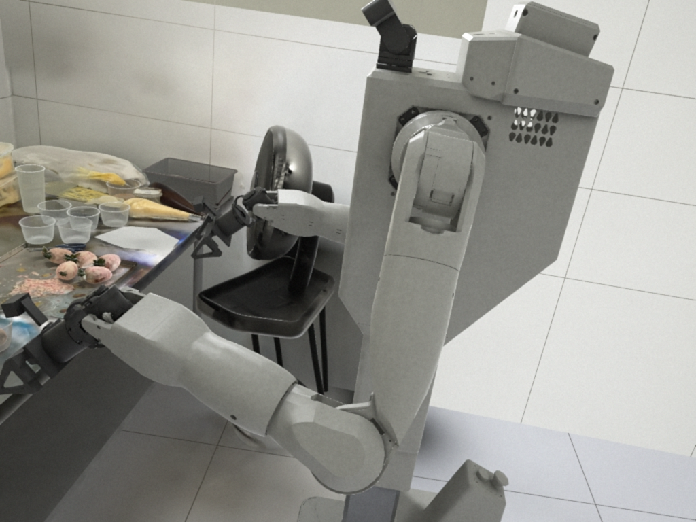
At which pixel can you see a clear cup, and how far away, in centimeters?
(67,231), 176.4 centimeters

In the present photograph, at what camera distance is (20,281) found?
1.549 meters

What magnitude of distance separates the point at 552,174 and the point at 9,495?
166.3cm

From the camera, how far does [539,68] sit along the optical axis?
35.28 inches

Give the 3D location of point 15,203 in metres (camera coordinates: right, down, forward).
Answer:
(-1.145, -0.198, 2.036)

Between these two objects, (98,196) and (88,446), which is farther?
(98,196)

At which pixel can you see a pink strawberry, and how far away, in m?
(94, 271), 1.570 m

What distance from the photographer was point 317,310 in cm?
212.2

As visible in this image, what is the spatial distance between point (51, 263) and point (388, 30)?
1195 millimetres

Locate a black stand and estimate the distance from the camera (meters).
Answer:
(287, 303), 2.129 meters

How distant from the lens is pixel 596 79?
898 mm

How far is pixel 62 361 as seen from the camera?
0.949 metres

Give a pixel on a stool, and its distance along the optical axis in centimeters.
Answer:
(315, 358), 225.5 centimeters

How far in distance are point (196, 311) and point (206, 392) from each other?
172.9cm

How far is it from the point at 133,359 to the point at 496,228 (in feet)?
2.107

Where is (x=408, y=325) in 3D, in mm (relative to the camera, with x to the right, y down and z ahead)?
(83, 89, 814)

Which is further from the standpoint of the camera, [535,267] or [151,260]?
[151,260]

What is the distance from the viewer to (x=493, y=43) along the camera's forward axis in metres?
0.914

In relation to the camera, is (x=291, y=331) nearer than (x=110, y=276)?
No

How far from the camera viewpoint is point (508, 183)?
101.4 centimetres

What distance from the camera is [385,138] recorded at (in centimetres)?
100.6
